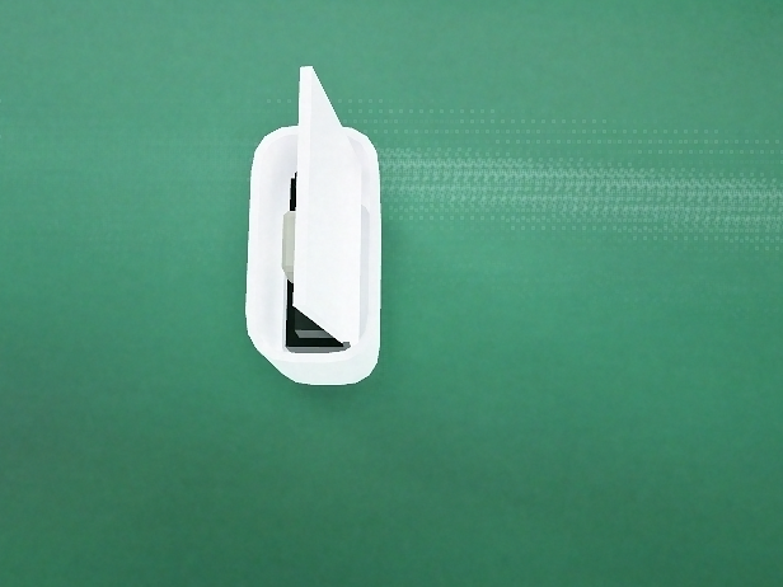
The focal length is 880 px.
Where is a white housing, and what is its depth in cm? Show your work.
Position in the image: (289, 252)
Edge pixels: (249, 224), (381, 226)
Span in pixels = √((381 − 249)² + (226 − 224)²) = 132 px
True span ≈ 2.7 cm
Distance from the camera = focal length × true span ÷ span in pixels = 880 × 2.7 ÷ 132 = 18.0 cm
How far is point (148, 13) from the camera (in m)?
0.242
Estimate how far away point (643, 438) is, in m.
0.215
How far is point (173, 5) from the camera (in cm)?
24.2
